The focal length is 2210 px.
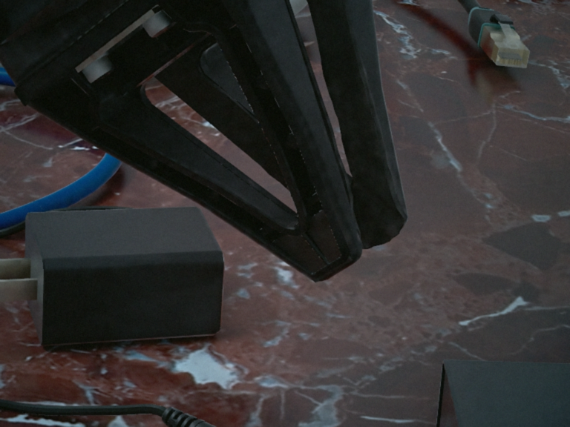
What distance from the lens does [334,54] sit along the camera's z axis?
1.625 ft

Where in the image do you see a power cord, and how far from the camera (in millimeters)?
(179, 417), 535 millimeters

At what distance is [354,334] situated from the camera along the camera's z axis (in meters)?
0.606

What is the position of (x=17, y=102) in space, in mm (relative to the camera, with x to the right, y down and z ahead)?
(-91, -38, 747)

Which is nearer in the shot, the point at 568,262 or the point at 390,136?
the point at 390,136

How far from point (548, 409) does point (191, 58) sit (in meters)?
0.118

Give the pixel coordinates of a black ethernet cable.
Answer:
(503, 50)

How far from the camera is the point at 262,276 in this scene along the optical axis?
636 mm

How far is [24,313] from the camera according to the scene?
0.605m

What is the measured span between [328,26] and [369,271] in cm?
16.0

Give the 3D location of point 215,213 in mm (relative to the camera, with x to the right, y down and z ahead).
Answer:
(-15, 0, 493)

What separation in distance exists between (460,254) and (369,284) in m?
0.036

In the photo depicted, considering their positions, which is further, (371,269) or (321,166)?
(371,269)

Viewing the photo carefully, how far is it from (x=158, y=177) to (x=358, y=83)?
49 mm

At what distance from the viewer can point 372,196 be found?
19.79 inches

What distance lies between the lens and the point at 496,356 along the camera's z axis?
0.599 metres

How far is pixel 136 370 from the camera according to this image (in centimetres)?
58.0

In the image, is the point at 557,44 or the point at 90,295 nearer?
the point at 90,295

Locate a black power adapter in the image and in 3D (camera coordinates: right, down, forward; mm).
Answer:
(141, 279), at (-38, 17, 583)

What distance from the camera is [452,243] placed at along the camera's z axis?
2.178 ft
